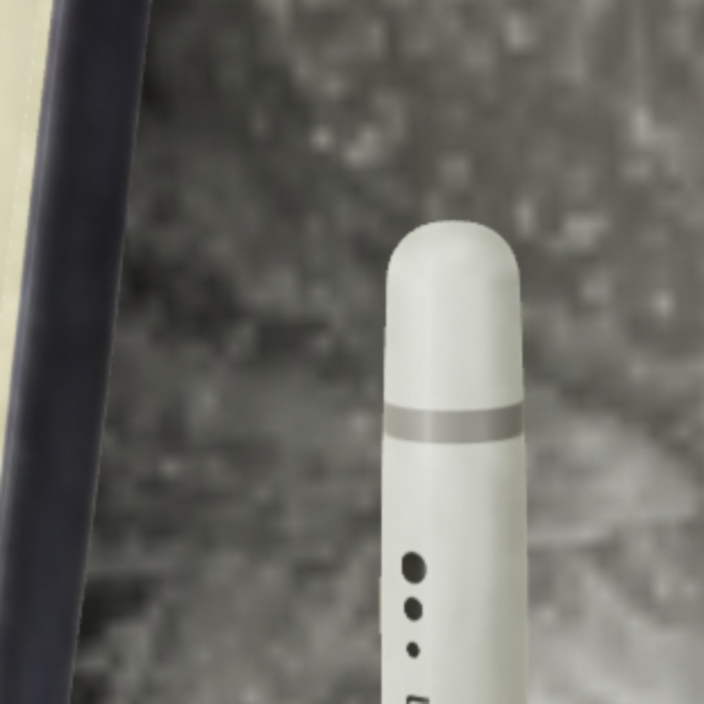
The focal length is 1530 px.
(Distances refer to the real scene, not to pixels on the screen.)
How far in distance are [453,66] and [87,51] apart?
0.191 ft

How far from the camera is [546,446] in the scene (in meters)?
0.187

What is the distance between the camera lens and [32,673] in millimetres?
146

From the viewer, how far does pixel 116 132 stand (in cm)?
14.2

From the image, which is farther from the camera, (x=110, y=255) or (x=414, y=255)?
(x=110, y=255)

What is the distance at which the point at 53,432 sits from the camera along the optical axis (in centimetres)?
14.2

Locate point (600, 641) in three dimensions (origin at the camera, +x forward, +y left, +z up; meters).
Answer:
(0.190, -0.031, -0.037)

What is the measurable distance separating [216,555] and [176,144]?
5.0 cm

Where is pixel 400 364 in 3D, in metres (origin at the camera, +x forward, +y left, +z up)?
(0.113, -0.004, -0.001)

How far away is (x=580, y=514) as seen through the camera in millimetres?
188

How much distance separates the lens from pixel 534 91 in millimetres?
182

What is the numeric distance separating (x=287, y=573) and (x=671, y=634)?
4.9cm

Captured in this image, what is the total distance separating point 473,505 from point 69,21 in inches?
2.20

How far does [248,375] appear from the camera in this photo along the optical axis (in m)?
0.188

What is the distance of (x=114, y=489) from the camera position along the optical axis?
19.1 cm

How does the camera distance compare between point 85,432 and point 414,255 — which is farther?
point 85,432

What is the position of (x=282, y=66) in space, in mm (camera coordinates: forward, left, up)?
(183, 8, 33)

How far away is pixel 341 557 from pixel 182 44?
65mm

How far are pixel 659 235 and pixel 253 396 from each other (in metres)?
0.053

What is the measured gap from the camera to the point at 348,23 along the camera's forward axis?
18.2 centimetres
